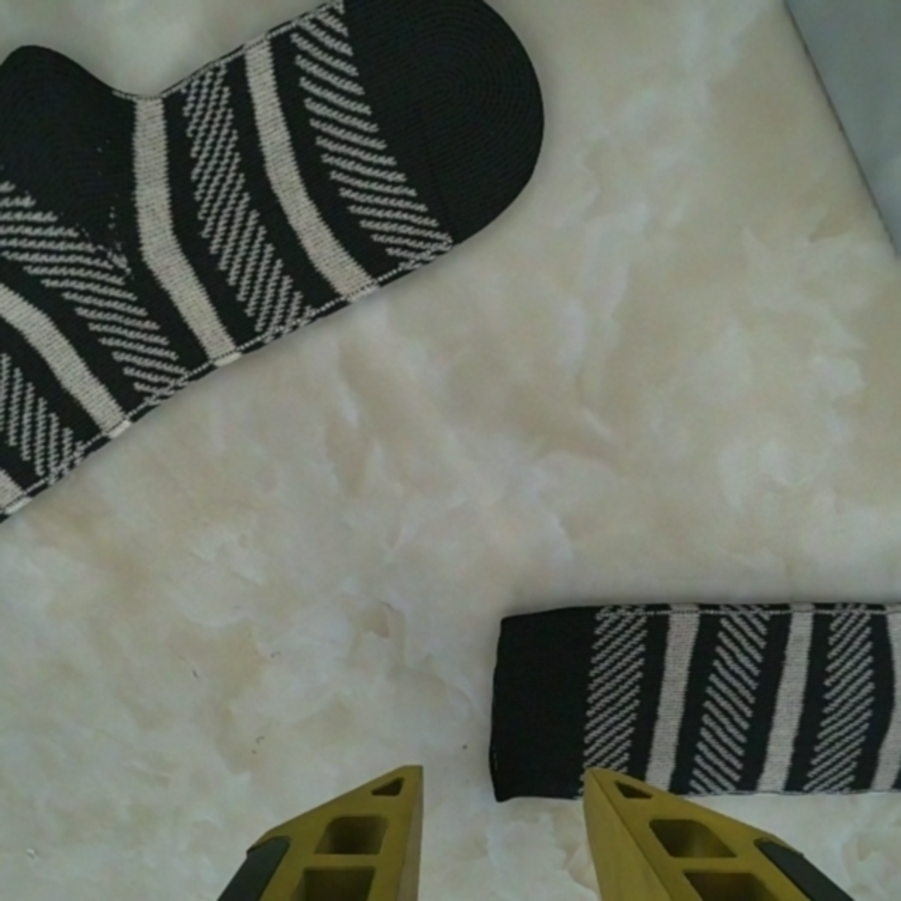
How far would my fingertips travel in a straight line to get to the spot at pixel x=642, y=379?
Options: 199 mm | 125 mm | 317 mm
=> 125 mm
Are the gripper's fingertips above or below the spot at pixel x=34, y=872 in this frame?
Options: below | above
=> above
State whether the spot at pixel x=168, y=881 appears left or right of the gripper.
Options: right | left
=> left
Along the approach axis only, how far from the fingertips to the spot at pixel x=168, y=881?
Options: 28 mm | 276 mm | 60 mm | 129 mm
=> 60 mm
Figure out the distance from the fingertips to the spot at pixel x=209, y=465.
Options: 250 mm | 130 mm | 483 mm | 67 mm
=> 130 mm
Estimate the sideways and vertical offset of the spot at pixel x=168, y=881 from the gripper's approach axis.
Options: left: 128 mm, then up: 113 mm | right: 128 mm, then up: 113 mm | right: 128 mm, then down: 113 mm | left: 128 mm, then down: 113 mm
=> left: 128 mm, then down: 113 mm
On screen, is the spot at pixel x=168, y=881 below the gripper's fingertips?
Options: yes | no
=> yes
